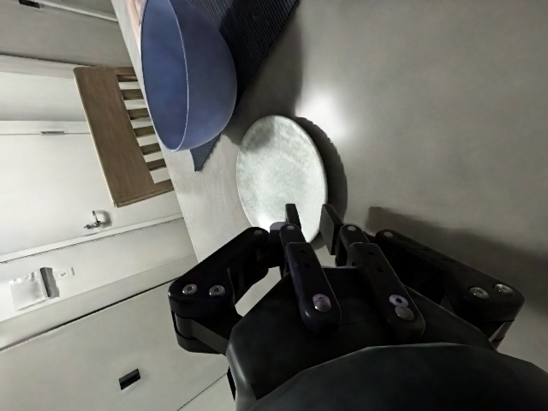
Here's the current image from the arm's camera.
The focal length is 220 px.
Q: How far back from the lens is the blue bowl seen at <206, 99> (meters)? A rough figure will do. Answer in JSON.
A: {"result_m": 0.21}
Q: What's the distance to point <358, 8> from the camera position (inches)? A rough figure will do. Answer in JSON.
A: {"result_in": 6}
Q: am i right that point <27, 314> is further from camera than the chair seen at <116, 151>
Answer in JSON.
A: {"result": true}
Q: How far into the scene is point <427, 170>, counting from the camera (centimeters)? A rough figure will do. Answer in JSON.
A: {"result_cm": 14}
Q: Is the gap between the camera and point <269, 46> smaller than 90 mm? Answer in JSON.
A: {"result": false}
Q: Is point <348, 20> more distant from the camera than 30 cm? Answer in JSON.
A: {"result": false}
